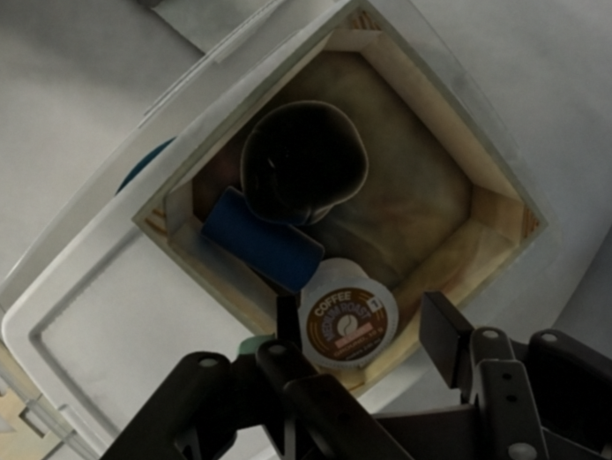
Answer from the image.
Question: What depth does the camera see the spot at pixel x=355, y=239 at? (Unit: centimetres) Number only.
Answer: 24.4

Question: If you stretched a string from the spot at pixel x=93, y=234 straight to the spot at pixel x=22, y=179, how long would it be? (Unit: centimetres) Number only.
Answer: 16.8

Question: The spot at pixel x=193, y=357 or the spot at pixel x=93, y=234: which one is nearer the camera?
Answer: spot at pixel x=193, y=357

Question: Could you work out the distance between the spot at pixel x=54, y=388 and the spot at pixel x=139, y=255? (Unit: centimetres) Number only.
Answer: 11.2

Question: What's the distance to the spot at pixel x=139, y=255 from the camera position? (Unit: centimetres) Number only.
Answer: 24.6

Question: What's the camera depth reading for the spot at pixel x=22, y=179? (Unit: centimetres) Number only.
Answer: 33.9

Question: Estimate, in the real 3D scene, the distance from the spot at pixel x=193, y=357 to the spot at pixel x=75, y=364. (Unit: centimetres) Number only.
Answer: 19.0

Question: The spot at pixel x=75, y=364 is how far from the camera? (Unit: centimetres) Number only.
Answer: 25.3

